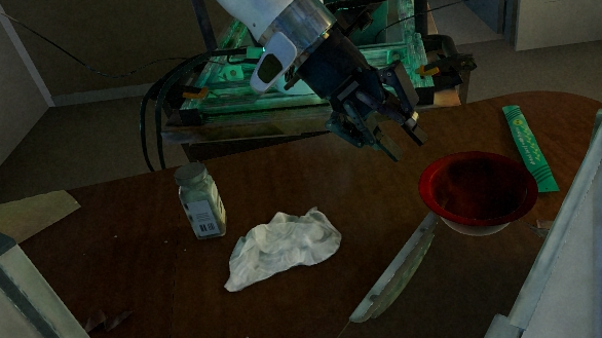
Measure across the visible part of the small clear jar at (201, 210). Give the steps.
Physical span ≈ 5.0 cm
Endpoints: (187, 216), (221, 202)
Span in pixels = √((221 − 187)² + (216 − 202)²) = 37 px
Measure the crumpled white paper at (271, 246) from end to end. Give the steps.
Physical span ≈ 14.8 cm
Endpoints: (229, 261), (332, 225)
Span in pixels = √((332 − 229)² + (261 − 225)²) = 109 px
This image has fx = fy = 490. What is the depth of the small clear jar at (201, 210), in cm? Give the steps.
Depth = focal length × physical span ÷ span in pixels = 490 × 5.0 ÷ 37 = 66.2 cm
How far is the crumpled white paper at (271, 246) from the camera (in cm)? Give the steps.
Depth = focal length × physical span ÷ span in pixels = 490 × 14.8 ÷ 109 = 66.5 cm
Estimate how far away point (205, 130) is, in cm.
98.5
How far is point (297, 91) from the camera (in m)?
0.969
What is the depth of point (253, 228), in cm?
68.7
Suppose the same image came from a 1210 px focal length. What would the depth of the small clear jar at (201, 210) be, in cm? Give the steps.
Depth = focal length × physical span ÷ span in pixels = 1210 × 5.0 ÷ 37 = 163.5 cm
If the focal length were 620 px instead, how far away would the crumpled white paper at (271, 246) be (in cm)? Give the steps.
Depth = focal length × physical span ÷ span in pixels = 620 × 14.8 ÷ 109 = 84.2 cm
